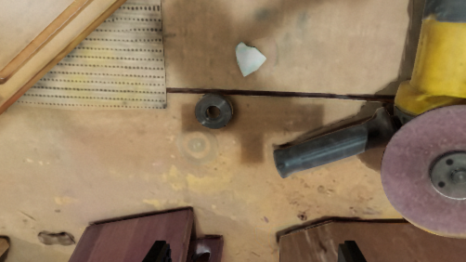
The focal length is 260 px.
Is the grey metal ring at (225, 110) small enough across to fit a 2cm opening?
No.
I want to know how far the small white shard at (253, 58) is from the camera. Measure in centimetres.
26.9cm.
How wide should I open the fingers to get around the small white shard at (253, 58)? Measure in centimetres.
3.1cm.
